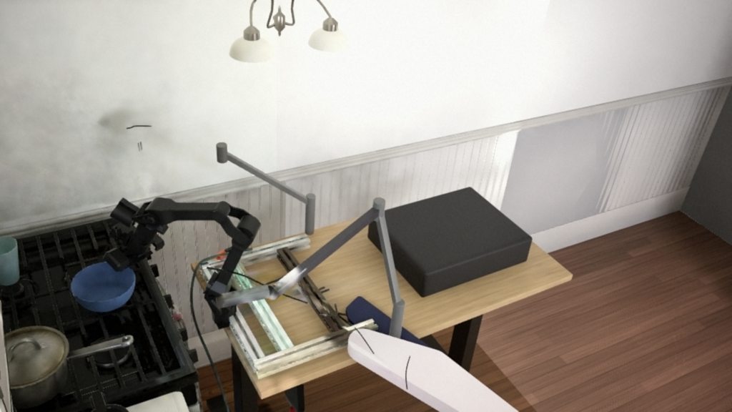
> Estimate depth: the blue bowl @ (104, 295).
Approximately 1.93 m.
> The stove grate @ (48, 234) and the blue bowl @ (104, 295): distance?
Approximately 0.38 m.
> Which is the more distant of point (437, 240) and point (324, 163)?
Point (324, 163).
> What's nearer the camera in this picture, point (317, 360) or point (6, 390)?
Point (6, 390).
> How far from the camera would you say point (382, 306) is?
Approximately 2.11 m.
